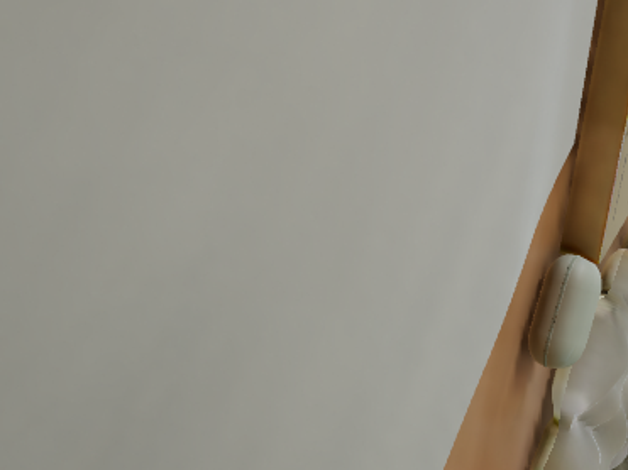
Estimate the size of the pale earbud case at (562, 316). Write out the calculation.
Physical size: about 5.0 cm
Edges: (549, 366), (580, 257)
Size in pixels = sqrt((580 - 549)^2 + (366 - 257)^2) = 113 px
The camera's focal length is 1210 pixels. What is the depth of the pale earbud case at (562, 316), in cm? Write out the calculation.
Distance from the camera = focal length * physical size / size in pixels = 1210 * 5.0 / 113 = 53.5 cm
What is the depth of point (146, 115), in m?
0.092
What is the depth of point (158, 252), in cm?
10.0
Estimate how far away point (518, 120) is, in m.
0.289
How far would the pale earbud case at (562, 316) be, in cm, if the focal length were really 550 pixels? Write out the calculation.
Distance from the camera = focal length * physical size / size in pixels = 550 * 5.0 / 113 = 24.3 cm
